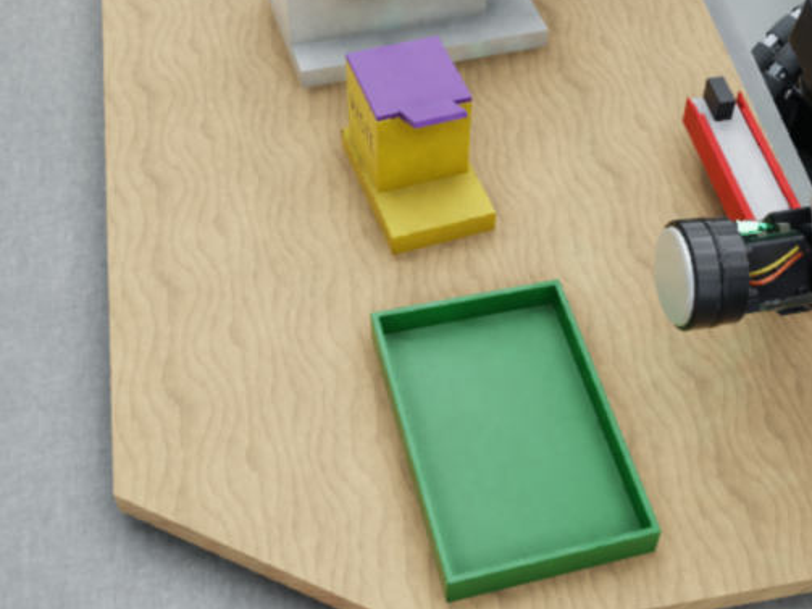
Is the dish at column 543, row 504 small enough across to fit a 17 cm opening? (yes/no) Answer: Yes
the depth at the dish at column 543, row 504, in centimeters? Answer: 49.8 cm
